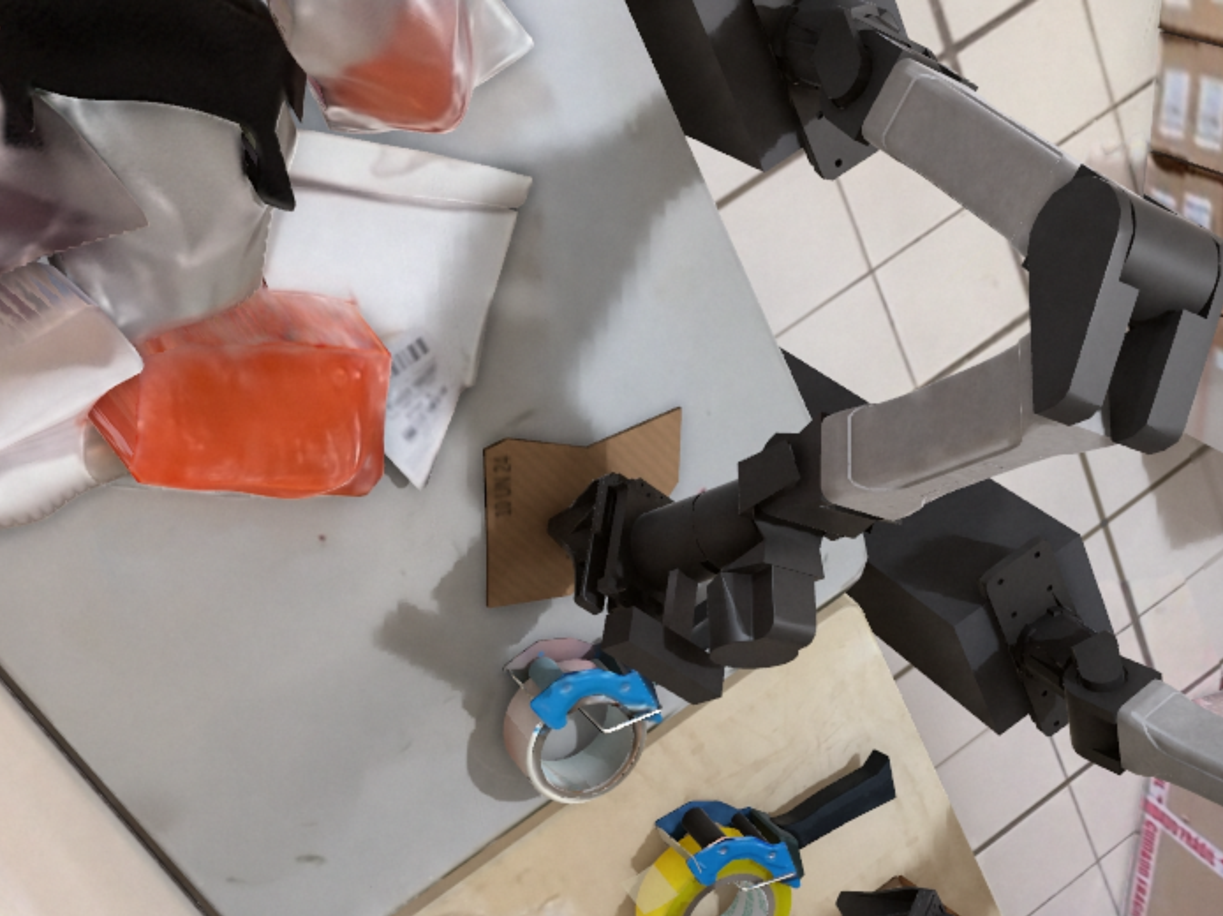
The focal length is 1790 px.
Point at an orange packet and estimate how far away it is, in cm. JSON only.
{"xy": [196, 395], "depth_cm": 109.2}
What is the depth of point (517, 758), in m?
1.334
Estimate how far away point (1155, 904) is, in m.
2.872
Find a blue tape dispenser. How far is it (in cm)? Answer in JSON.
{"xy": [778, 867], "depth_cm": 145.8}
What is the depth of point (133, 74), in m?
1.013
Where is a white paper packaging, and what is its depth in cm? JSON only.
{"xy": [372, 235], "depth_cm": 115.5}
